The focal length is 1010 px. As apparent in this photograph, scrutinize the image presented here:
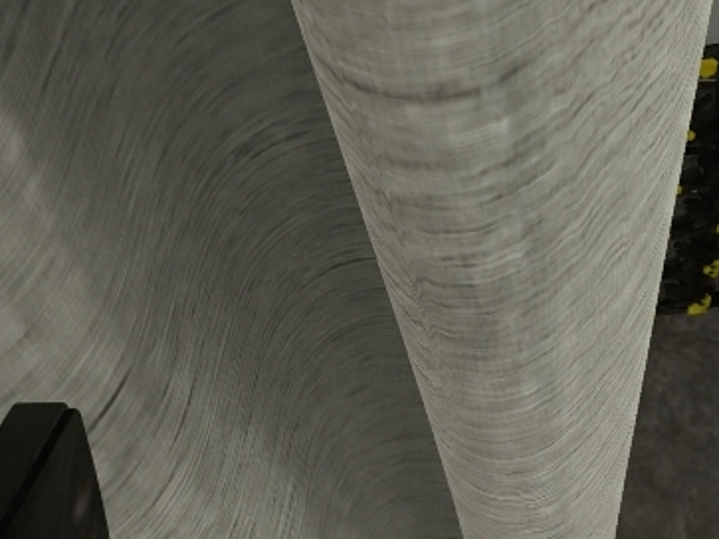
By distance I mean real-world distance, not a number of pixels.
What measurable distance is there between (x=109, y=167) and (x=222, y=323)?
89 millimetres

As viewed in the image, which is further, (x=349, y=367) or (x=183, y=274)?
(x=349, y=367)

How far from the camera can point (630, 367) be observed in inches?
9.39

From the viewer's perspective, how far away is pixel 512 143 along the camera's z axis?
130 mm

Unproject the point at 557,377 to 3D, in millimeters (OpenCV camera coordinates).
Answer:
(39, 21, 197)

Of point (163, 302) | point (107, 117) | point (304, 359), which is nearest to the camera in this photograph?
point (107, 117)

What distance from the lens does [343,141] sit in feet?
0.468

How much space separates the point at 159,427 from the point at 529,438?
102mm

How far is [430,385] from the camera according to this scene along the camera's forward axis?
20.5cm

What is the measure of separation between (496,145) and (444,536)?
1.667ft

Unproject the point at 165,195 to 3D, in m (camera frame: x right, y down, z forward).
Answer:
(-0.048, -0.019, 0.260)

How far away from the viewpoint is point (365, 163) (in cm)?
14.0

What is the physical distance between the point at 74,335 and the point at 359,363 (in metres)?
0.206

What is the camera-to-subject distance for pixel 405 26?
110 mm

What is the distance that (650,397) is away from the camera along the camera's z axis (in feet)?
5.428

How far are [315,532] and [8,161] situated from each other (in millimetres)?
287

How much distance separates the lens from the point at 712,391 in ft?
5.402

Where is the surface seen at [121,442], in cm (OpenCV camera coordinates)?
(-5.6, 4.2, 25.1)

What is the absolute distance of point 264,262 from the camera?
0.328 meters

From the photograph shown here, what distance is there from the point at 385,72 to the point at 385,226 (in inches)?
1.57

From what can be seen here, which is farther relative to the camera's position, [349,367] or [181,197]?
[349,367]

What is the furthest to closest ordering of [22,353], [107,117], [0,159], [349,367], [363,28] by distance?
[349,367]
[107,117]
[22,353]
[0,159]
[363,28]

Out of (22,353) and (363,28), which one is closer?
(363,28)
